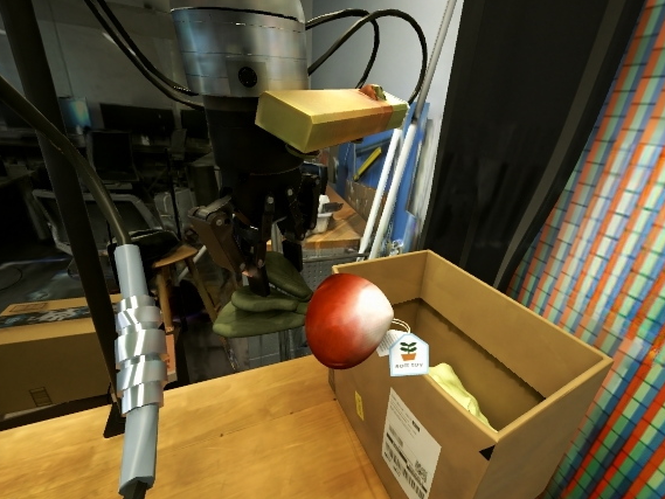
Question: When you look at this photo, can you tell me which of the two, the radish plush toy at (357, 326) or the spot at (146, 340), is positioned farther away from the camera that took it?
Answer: The radish plush toy at (357, 326).

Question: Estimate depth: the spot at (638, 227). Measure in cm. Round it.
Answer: 49cm.

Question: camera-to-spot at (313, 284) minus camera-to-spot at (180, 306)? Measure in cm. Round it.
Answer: -67cm.

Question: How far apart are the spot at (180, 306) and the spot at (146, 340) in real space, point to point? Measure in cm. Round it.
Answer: 218cm.

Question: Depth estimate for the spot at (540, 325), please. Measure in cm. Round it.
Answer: 47cm.

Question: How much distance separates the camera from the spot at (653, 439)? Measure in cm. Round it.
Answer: 48cm.

